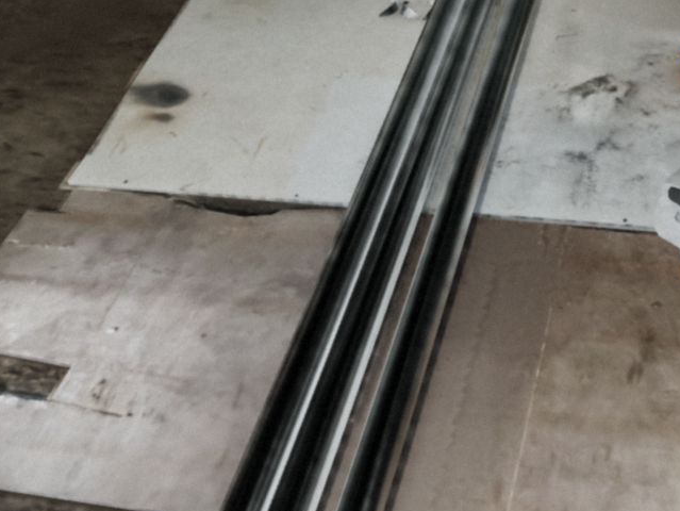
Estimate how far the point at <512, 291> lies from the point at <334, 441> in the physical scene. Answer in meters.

0.37

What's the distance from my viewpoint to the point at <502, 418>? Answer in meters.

1.57

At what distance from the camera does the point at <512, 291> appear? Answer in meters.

1.74

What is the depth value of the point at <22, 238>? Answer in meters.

1.97

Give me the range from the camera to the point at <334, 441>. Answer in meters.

1.54

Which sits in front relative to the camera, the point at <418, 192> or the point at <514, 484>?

point at <514, 484>

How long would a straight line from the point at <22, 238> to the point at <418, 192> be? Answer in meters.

0.63

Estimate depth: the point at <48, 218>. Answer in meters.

2.00

